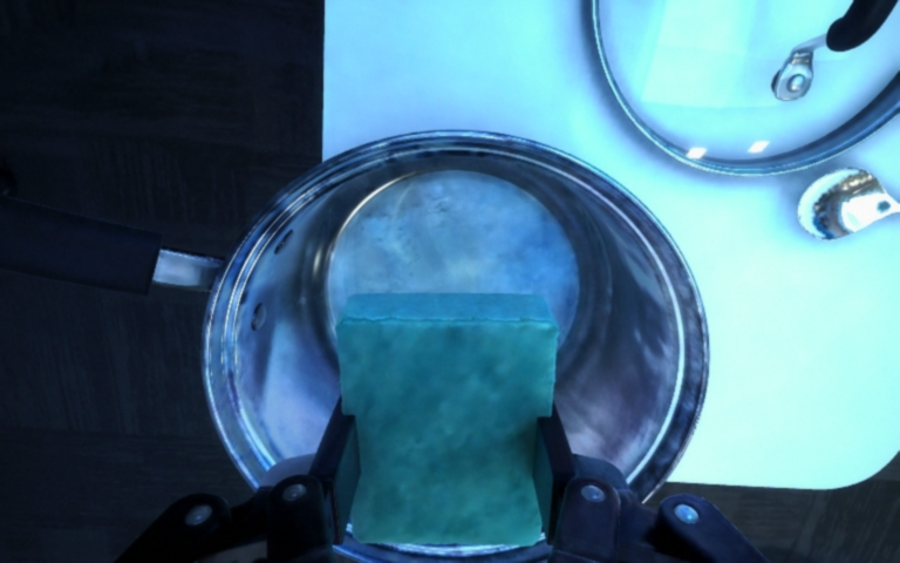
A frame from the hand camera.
**Question:** How far must I push the gripper forward so the fingertips line up with the silver spoon at (x=859, y=208) (inches)?
**Answer:** Estimated 4.5 inches.

**Question:** Before grasping the silver spoon at (x=859, y=208), what lateral and vertical alignment move is needed (inches)?
**Answer:** That's 8.3 inches right and 1.8 inches up.

